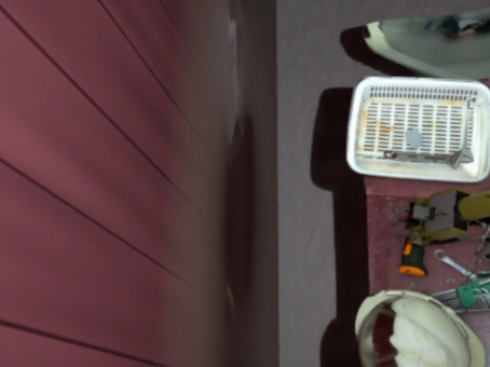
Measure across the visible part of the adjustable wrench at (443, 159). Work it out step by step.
Actual size ≈ 18.3 cm
Opposite edges: (396, 160), (473, 159)
Size in pixels = sqrt((473 - 396)^2 + (160 - 159)^2) = 77 px
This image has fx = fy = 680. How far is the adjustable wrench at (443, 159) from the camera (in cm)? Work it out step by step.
Depth = focal length * actual size / size in pixels = 680 * 18.3 / 77 = 161.6 cm
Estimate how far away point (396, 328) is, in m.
1.36
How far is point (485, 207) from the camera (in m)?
1.29
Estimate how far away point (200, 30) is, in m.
1.80
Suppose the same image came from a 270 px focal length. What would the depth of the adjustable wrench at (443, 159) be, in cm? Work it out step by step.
Depth = focal length * actual size / size in pixels = 270 * 18.3 / 77 = 64.2 cm
